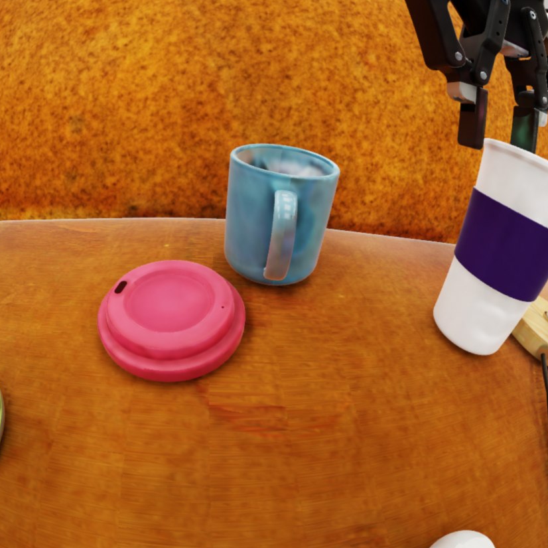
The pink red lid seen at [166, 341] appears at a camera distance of 5.9 inches.
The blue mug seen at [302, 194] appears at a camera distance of 7.2 inches.
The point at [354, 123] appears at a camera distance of 13.7 inches.
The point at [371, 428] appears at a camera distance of 6.0 inches.
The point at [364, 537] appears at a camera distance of 4.0 inches.
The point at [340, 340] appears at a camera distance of 7.9 inches.
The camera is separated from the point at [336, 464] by 5.2 inches.
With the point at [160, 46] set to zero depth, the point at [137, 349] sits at -4.5 inches.
